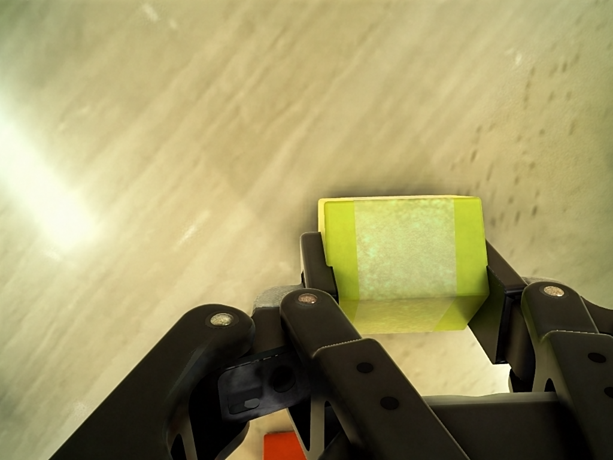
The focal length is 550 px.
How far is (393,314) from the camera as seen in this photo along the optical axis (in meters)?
0.14

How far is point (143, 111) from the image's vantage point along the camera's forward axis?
0.16 metres

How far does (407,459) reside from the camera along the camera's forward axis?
0.07 meters

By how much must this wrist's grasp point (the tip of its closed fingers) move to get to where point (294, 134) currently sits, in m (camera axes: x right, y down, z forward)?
(-0.027, -0.037, -0.004)

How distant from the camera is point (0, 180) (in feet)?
0.53

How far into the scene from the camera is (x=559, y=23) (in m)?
0.15

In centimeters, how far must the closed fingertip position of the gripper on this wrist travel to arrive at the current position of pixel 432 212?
3.0

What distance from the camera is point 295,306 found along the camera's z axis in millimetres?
114

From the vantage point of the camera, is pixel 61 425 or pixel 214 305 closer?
pixel 214 305

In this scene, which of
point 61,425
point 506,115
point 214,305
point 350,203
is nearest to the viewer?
point 214,305

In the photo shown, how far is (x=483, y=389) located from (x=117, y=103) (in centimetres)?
15.9

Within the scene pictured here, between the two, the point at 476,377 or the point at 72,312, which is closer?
the point at 72,312

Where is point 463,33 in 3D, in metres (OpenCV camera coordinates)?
(0.043, -0.055, 0.154)

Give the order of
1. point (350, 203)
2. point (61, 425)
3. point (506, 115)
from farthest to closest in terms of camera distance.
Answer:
point (61, 425)
point (506, 115)
point (350, 203)

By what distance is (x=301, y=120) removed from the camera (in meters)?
0.16

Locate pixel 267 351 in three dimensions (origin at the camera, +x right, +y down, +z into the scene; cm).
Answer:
(-0.8, 2.4, 11.1)

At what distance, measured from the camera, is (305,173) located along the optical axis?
0.549 ft

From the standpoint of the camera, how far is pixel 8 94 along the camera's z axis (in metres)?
0.15

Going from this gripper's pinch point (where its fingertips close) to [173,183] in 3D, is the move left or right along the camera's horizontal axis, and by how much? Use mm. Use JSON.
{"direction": "left", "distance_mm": 64}

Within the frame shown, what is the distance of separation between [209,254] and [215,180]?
0.081 ft

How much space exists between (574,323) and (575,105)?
0.275 feet

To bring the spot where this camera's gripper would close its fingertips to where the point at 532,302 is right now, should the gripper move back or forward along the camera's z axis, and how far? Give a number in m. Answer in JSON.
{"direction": "back", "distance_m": 0.051}

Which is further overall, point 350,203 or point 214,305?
point 350,203

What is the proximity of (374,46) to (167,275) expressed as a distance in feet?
0.31

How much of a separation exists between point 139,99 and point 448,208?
9.0cm

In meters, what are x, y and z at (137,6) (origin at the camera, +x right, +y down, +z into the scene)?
(-0.045, -0.059, 0.146)

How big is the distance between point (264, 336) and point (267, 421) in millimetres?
101
